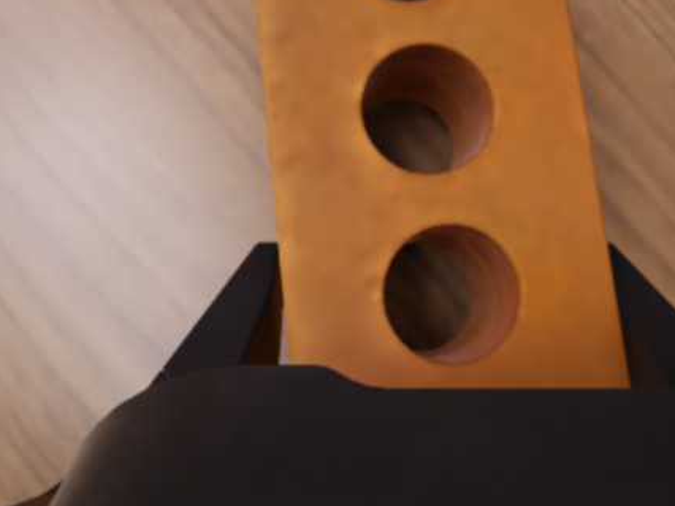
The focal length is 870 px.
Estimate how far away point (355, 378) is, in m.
0.13
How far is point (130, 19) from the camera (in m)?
0.19
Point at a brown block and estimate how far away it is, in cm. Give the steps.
Pixel: (515, 165)
Edges: (266, 126), (582, 95)
Span in the image = sqrt((582 - 266)**2 + (126 - 95)**2) = 318 px
Real span ~ 4.9 cm
Depth = focal length * real span / span in the image = 870 * 4.9 / 318 = 13.4 cm
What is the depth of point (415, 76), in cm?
15.6
